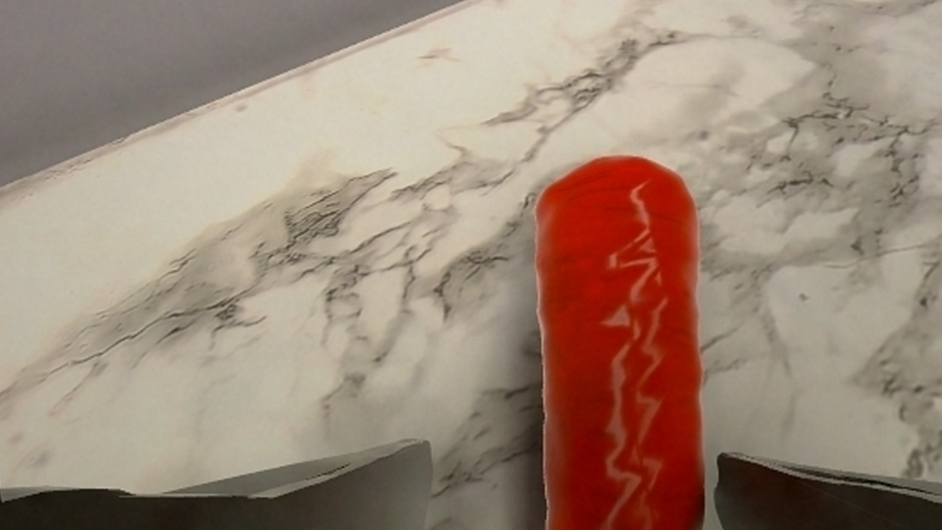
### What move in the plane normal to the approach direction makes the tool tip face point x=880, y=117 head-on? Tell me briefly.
Move the gripper 13.1 centimeters right and 5.1 centimeters up.

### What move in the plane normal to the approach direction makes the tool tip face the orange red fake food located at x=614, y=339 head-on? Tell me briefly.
Move the gripper 0.9 centimeters right and 1.7 centimeters up.

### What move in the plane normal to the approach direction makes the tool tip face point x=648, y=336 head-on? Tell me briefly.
Move the gripper 1.6 centimeters right and 1.7 centimeters up.

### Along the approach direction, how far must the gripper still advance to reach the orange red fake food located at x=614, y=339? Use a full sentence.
The orange red fake food located at x=614, y=339 is 1.1 centimeters ahead.

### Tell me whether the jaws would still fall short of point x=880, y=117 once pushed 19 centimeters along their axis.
no

